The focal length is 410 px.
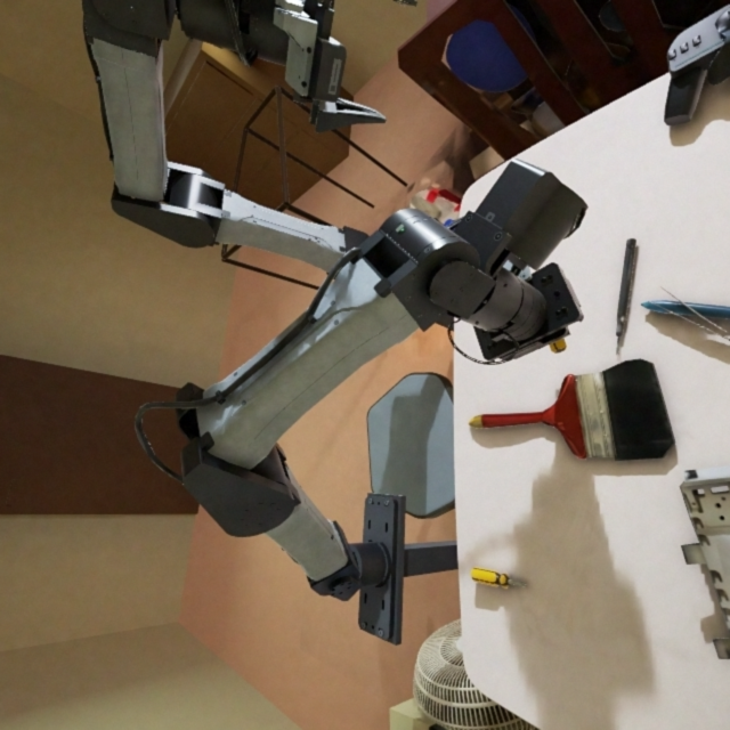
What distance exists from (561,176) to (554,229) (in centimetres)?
34.8

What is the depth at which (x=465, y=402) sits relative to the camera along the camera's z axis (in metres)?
0.614

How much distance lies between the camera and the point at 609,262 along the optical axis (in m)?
0.504

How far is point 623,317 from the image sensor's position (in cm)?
47.0

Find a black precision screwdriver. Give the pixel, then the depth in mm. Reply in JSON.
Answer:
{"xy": [630, 250], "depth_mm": 478}

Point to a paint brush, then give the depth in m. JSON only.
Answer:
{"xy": [617, 430], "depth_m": 0.445}

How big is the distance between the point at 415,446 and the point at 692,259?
629mm

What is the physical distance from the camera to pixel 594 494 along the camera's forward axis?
18.01 inches

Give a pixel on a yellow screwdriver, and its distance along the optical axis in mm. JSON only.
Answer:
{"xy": [505, 582], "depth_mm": 497}

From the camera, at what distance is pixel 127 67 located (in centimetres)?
38.5

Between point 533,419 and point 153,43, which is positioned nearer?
point 153,43

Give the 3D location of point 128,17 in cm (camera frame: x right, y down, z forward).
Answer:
(-20.2, -29.6, 34.5)

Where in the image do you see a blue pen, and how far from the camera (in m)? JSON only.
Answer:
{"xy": [712, 311], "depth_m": 0.406}

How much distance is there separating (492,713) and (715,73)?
1044 mm

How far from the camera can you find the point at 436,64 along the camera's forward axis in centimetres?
71.9

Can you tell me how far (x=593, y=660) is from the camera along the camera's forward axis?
42.3cm

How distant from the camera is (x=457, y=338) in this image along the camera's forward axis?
2.145 feet

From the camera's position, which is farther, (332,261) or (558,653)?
(332,261)

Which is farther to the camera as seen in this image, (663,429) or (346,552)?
(346,552)

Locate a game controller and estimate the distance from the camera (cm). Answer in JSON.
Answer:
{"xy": [695, 45], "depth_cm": 44.7}

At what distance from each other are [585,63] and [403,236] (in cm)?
70.8

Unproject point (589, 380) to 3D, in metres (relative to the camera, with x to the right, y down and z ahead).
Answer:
(0.262, 0.018, 0.474)
